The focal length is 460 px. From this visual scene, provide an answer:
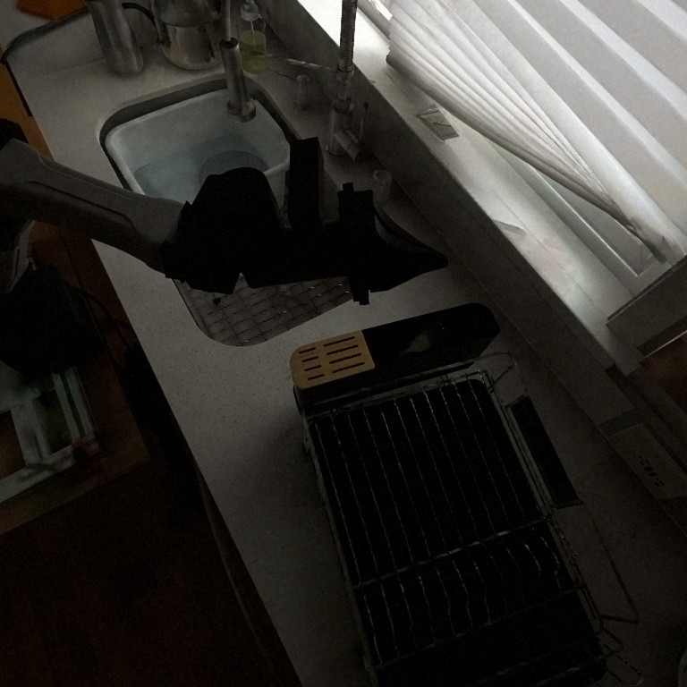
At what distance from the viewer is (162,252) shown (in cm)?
45.6

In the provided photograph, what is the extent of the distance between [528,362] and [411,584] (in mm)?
446

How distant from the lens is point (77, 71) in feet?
3.580

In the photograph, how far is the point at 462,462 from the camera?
71.0cm

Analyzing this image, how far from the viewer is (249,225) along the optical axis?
0.393m

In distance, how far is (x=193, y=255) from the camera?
0.462 m

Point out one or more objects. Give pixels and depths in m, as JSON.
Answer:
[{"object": "black dish rack", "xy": [453, 538], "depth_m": 0.664}, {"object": "tap faucet", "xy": [338, 135], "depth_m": 0.974}, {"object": "slotted wooden utensil", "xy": [330, 356], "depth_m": 0.616}, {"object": "metal sink grid", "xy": [216, 301], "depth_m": 1.099}]

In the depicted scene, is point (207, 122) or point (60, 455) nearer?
point (60, 455)

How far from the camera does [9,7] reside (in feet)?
3.844

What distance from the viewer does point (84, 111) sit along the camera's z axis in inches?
40.82

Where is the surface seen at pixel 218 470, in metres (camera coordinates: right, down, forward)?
(-0.198, 0.201, 0.726)

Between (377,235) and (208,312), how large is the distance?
2.566ft

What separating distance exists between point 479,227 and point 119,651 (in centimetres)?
154.4

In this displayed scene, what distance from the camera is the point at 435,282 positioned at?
2.993 feet

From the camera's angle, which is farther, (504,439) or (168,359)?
(168,359)

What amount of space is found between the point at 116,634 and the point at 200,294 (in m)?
1.079

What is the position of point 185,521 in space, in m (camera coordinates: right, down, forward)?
(-0.526, 0.592, 1.523)
